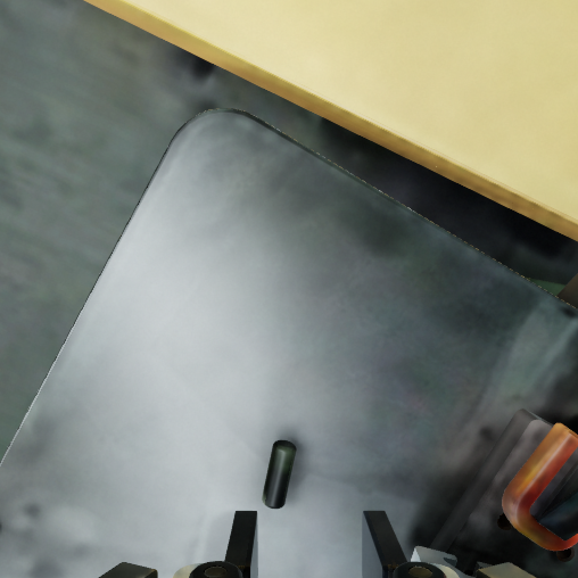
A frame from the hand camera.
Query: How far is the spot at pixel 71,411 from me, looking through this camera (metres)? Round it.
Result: Approximately 0.21 m.
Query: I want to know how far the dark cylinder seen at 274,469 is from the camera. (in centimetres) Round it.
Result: I'd say 21 cm.
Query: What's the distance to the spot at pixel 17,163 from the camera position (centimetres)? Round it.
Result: 95 cm from the camera.
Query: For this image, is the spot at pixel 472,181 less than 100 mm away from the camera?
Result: Nope.
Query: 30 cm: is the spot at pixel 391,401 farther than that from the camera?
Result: Nope.
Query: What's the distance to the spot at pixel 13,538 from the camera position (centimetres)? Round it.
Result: That's 22 cm.
